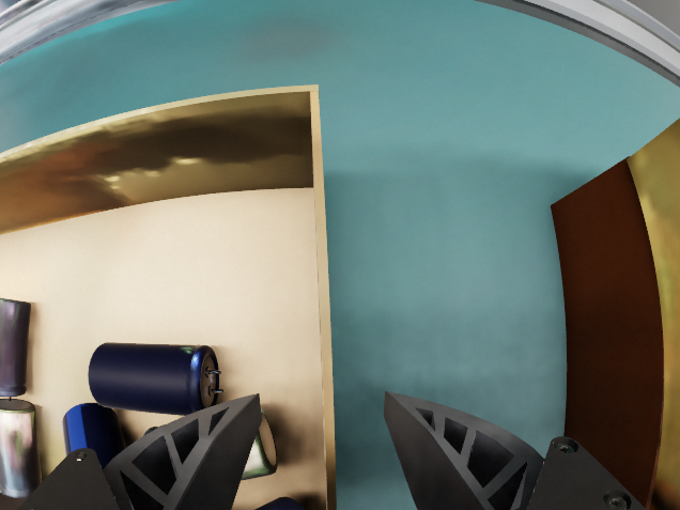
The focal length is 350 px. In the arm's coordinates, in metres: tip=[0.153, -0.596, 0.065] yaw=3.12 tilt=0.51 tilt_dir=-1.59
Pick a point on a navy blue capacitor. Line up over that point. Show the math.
Navy blue capacitor: pixel (160, 383)
Spot straight below the gripper: (321, 414)
Error right in the image: about -0.071 m
Error up in the image: about 0.013 m
Image right, in the arm's axes = (cos(yaw), sin(yaw)) = (cos(3.12), sin(3.12)) = (-1.000, 0.022)
Image up, in the arm's axes = (-sin(yaw), cos(yaw)) = (-0.022, -1.000)
Move = error right * image right + error up * image up = -0.071 * (-1.000, 0.022) + 0.013 * (-0.022, -1.000) = (0.071, -0.015) m
New position = tip + move = (0.153, -0.596) + (0.071, -0.015) = (0.224, -0.611) m
Distance to move = sqrt(0.071^2 + (-0.015)^2) = 0.073 m
Lined up before the move (within 0.02 m)? 0.073 >= 0.02, so no
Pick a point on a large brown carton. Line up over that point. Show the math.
Large brown carton: pixel (595, 257)
Spot straight below the gripper: (321, 414)
Error right in the image: about 0.162 m
Error up in the image: about 0.071 m
Image right, in the arm's axes = (cos(yaw), sin(yaw)) = (cos(3.12), sin(3.12)) = (-1.000, 0.022)
Image up, in the arm's axes = (-sin(yaw), cos(yaw)) = (-0.022, -1.000)
Move = error right * image right + error up * image up = 0.162 * (-1.000, 0.022) + 0.071 * (-0.022, -1.000) = (-0.164, -0.067) m
New position = tip + move = (0.153, -0.596) + (-0.164, -0.067) = (-0.011, -0.663) m
Distance to move = sqrt((-0.164)^2 + (-0.067)^2) = 0.177 m
Lined up before the move (within 0.02 m)? 0.177 >= 0.02, so no
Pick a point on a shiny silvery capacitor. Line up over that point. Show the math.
Shiny silvery capacitor: pixel (19, 415)
Spot straight below the gripper: (321, 414)
Error right in the image: about -0.186 m
Error up in the image: about -0.013 m
Image right, in the arm's axes = (cos(yaw), sin(yaw)) = (cos(3.12), sin(3.12)) = (-1.000, 0.022)
Image up, in the arm's axes = (-sin(yaw), cos(yaw)) = (-0.022, -1.000)
Move = error right * image right + error up * image up = -0.186 * (-1.000, 0.022) + (-0.013) * (-0.022, -1.000) = (0.186, 0.009) m
New position = tip + move = (0.153, -0.596) + (0.186, 0.009) = (0.339, -0.587) m
Distance to move = sqrt(0.186^2 + 0.009^2) = 0.186 m
Lined up before the move (within 0.02 m)? 0.186 >= 0.02, so no
